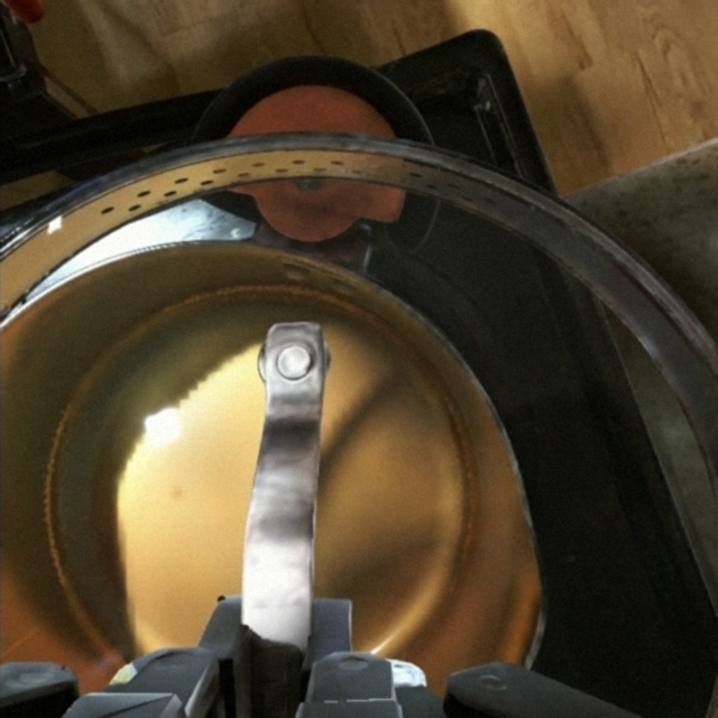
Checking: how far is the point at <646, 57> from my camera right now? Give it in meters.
1.33 m

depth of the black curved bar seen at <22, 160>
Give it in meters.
0.51 m

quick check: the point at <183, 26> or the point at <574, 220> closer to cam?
the point at <574, 220>

